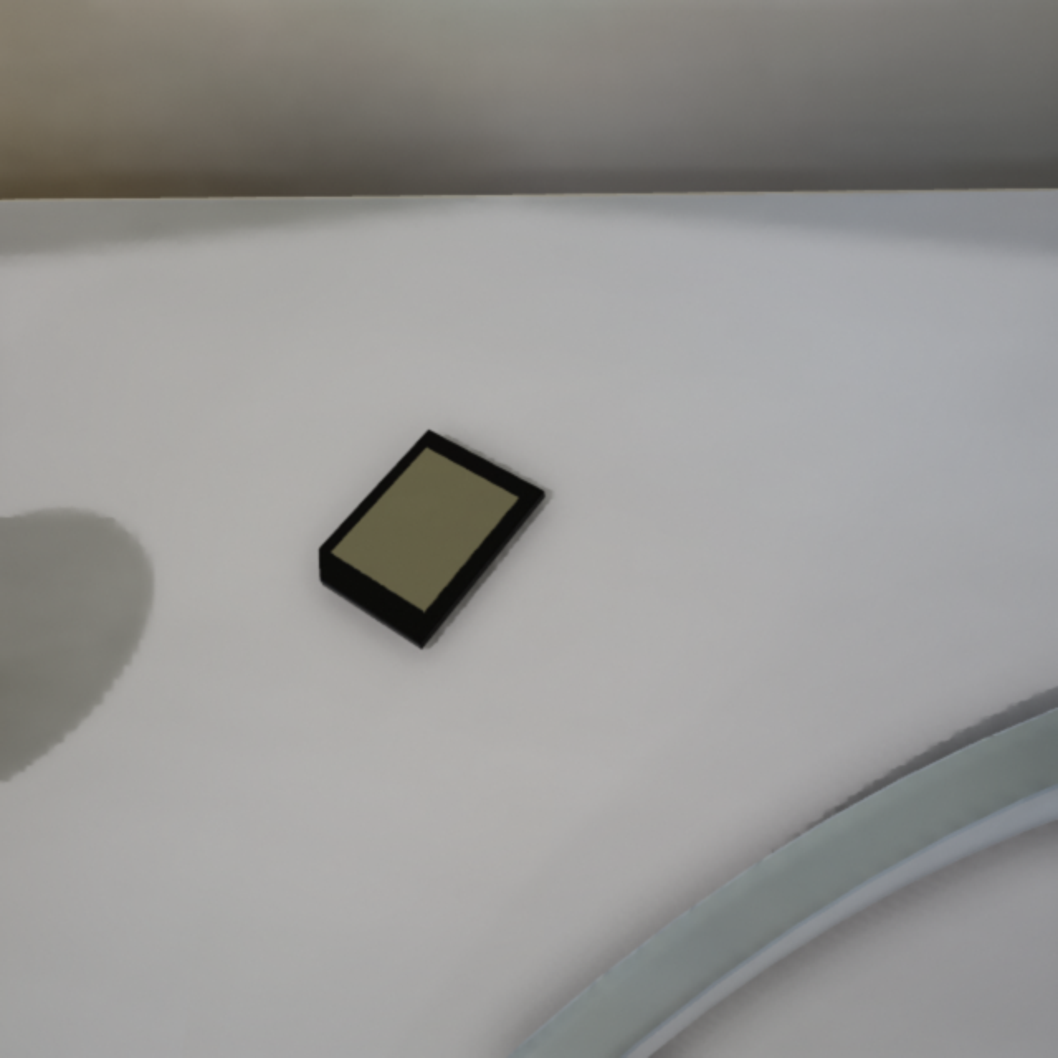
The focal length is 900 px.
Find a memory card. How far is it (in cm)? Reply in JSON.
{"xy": [442, 486], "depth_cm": 14.6}
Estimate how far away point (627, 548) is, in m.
0.14
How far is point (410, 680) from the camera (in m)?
0.13
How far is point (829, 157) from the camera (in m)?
0.21
